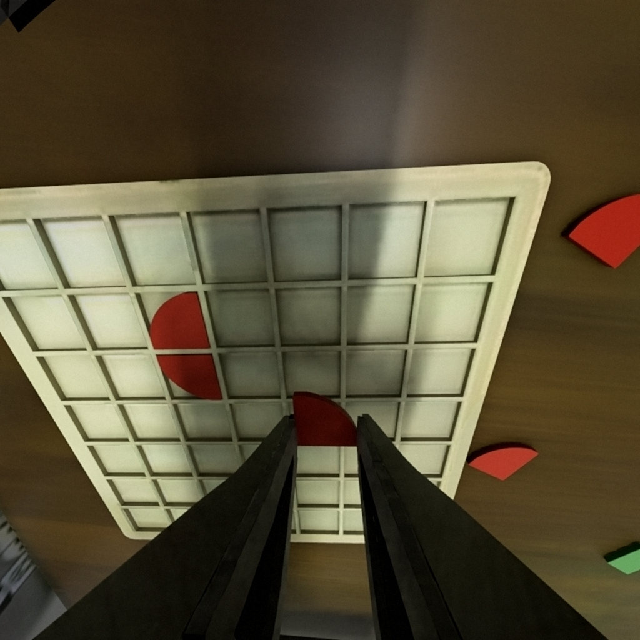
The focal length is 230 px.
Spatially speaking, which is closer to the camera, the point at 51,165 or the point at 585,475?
the point at 51,165

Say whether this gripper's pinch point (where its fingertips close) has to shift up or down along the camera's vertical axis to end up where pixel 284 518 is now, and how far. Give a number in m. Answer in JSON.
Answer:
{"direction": "down", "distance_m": 0.018}

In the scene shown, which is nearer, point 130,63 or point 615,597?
point 130,63

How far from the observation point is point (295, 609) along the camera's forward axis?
216 mm

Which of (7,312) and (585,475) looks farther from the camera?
(585,475)

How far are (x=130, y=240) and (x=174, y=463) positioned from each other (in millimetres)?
126

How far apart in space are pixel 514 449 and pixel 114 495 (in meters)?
0.239

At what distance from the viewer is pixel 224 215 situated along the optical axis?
8.5 cm

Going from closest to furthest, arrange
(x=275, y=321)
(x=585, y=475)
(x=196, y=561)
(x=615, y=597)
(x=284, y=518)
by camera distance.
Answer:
(x=196, y=561), (x=284, y=518), (x=275, y=321), (x=585, y=475), (x=615, y=597)

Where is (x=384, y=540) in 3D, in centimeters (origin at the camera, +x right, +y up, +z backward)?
(1.8, -6.3, -6.7)

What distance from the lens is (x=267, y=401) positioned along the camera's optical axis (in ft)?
0.377

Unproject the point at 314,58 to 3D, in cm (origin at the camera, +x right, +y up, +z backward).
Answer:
(-0.2, 7.9, -7.1)

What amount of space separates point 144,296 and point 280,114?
8.7 centimetres

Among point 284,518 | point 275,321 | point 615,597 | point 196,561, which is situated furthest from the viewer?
point 615,597

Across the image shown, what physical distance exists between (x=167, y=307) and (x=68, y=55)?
8.2 cm

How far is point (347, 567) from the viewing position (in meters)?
0.185

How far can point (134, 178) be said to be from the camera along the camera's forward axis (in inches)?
3.34

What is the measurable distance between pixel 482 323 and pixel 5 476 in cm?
29.8

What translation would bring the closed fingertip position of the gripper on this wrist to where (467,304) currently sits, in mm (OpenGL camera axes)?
(58, 49, -2)

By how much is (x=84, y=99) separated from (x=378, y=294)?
12.0 centimetres

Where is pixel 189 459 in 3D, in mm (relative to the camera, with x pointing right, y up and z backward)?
(-75, -80, -133)

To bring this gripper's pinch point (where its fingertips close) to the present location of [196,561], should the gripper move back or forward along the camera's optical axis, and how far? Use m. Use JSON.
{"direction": "back", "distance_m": 0.058}

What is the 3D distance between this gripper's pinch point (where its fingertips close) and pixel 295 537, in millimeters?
126

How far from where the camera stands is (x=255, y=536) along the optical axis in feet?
0.141

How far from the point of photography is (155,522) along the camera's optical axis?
0.534 ft

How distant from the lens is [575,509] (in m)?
0.149

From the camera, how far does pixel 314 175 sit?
7.7 cm
